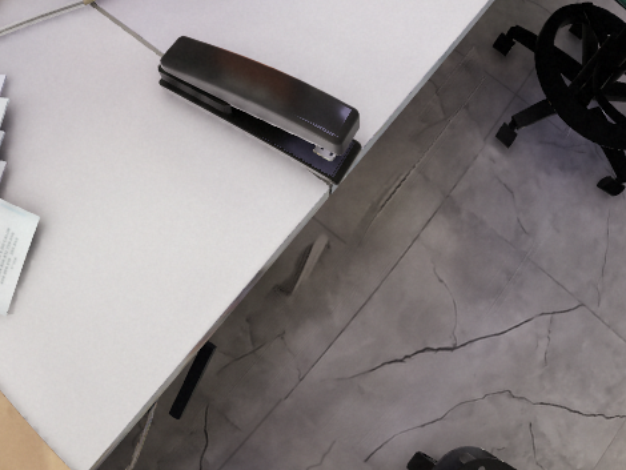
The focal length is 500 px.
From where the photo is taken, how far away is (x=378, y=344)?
1147mm

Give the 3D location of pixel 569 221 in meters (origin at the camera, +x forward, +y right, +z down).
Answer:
(1.209, 0.680, -0.028)

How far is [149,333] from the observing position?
32.8 centimetres

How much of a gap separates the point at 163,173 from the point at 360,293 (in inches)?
34.19

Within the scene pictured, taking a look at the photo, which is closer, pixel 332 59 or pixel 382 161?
pixel 332 59

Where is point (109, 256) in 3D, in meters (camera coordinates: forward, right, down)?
(0.338, -0.145, 0.016)

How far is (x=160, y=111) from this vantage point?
1.183 feet

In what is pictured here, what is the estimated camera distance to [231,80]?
0.306m

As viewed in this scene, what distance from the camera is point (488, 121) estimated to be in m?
1.262

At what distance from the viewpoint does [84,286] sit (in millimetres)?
333

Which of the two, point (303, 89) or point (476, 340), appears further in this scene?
point (476, 340)

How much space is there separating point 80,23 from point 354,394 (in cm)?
97.8

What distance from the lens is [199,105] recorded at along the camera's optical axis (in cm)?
34.7

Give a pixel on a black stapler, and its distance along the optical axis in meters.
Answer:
(195, 75), 0.315 meters

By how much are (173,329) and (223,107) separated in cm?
15.7

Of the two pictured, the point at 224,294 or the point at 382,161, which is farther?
the point at 382,161

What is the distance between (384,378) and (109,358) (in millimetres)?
899

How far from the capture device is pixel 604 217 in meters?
1.212
